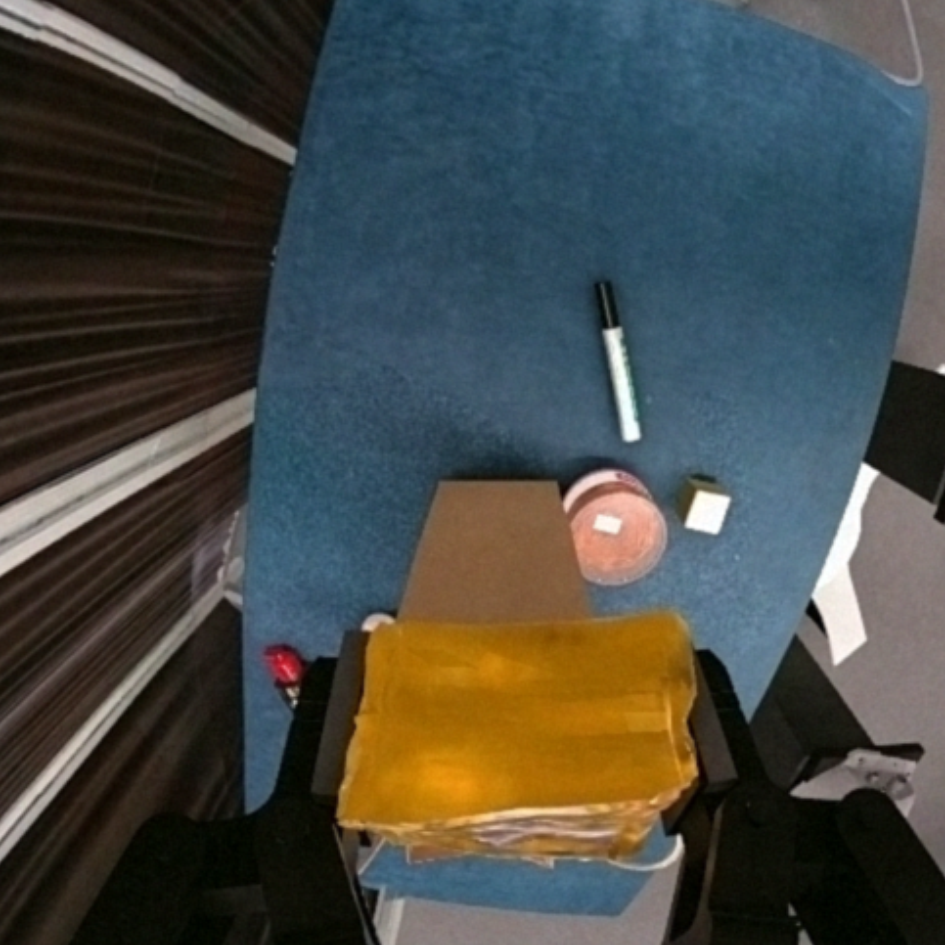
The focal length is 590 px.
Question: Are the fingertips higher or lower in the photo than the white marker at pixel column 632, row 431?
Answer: In the photo, the fingertips appear lower than the white marker at pixel column 632, row 431.

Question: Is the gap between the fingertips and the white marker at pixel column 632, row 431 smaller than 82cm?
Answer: yes

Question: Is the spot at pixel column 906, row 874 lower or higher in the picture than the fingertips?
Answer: In the picture, the spot at pixel column 906, row 874 appears lower than the fingertips.

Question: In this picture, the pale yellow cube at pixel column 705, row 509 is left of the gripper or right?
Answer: Should be right.

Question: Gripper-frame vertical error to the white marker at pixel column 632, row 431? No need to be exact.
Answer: It's 14cm down in the gripper's frame.

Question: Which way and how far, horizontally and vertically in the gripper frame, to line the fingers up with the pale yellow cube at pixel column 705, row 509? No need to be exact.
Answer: You'd move 19cm right and 20cm down.

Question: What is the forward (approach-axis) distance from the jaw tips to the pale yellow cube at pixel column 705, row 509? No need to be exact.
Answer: Roughly 32cm ahead of the tips.

